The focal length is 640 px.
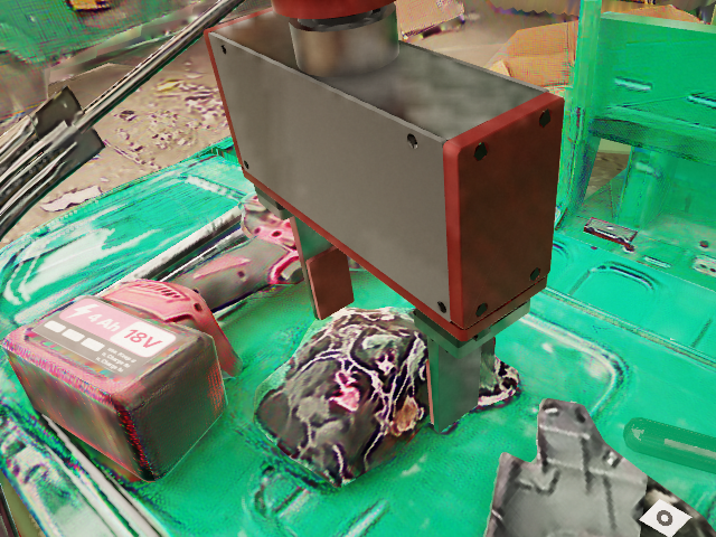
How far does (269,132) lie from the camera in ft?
0.87

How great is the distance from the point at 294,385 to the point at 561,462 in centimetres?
15.9

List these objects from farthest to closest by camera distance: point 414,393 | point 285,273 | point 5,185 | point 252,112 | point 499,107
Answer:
1. point 5,185
2. point 285,273
3. point 414,393
4. point 252,112
5. point 499,107

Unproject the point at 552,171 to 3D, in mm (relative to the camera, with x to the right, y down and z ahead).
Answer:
(60, -30, 197)

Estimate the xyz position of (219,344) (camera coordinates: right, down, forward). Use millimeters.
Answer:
(-91, 50, 420)

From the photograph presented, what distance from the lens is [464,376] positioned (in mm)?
275

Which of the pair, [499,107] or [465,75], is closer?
[499,107]

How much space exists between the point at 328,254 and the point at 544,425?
14.9 centimetres

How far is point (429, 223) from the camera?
0.20 meters

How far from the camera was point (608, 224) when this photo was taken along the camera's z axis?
100.0 cm

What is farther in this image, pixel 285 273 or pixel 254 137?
pixel 285 273

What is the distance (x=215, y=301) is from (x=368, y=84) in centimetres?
30.0

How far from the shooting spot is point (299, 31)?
21.2 centimetres

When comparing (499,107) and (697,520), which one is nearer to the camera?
(499,107)

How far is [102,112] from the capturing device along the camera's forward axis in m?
0.62

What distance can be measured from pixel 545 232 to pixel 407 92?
0.07 m

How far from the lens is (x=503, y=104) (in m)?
0.18

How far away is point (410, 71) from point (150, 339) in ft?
0.79

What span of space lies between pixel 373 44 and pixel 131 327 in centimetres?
25.4

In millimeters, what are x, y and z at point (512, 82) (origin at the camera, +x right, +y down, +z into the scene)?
(48, -57, 195)

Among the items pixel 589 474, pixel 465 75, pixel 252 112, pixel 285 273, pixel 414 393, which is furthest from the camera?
pixel 285 273

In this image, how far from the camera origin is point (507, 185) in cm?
18.7

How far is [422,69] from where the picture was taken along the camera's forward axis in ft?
0.69
